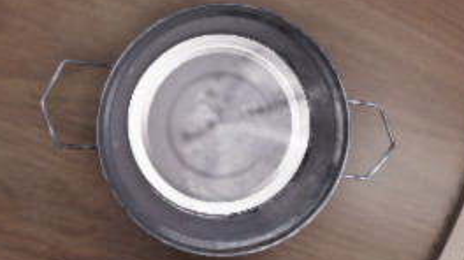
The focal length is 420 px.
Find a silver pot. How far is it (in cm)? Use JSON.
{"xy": [241, 137], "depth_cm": 18.6}
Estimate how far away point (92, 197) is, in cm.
18.7
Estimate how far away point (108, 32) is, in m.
0.181
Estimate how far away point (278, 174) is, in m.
0.189
